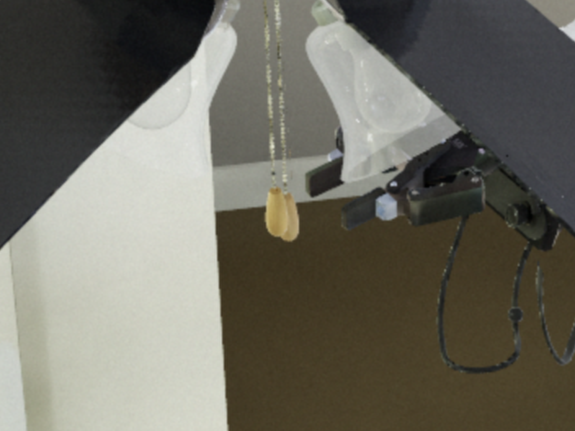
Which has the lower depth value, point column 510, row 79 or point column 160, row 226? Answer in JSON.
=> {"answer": "point column 510, row 79"}
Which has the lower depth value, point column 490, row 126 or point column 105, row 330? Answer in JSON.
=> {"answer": "point column 490, row 126"}
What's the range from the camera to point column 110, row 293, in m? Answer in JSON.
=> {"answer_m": 5.43}
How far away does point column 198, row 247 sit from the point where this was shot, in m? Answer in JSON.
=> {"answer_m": 5.40}
